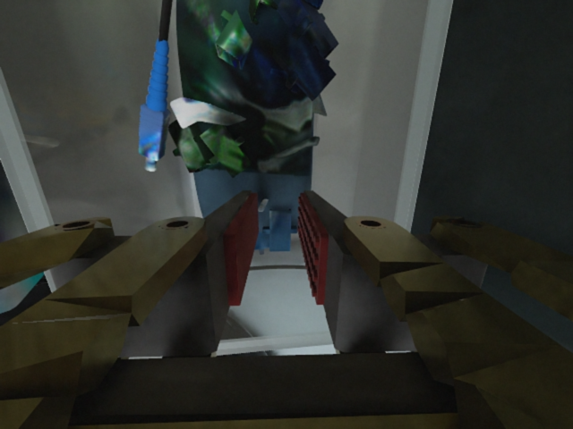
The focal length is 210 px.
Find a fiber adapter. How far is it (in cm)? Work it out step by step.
Location: (279, 224)
Edges: (279, 210), (279, 251)
Apparent size = 251 − 210 = 41 px
Physical size ≈ 2.6 cm
Depth = focal length × physical size ÷ apparent size = 210 × 2.6 ÷ 41 = 13.3 cm
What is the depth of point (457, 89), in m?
0.066
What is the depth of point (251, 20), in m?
0.089
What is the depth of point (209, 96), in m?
0.110
